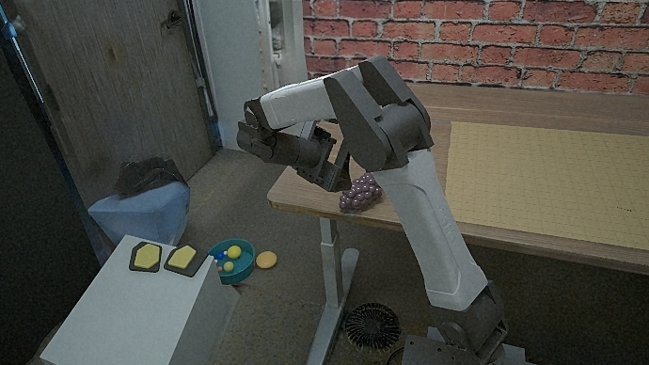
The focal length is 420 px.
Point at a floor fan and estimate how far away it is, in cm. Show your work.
Pixel: (374, 325)
Opposite edges: (352, 310), (394, 351)
Apparent size = √((394 - 352)² + (351 - 310)²) = 59 px
Real size ≈ 21.2 cm
Distance from the camera = focal length × real size / apparent size = 420 × 21.2 / 59 = 150.9 cm
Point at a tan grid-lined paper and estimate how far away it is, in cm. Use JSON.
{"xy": [490, 175], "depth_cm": 99.5}
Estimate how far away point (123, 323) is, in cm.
141.9
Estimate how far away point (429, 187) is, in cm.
50.3
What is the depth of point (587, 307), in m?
1.64
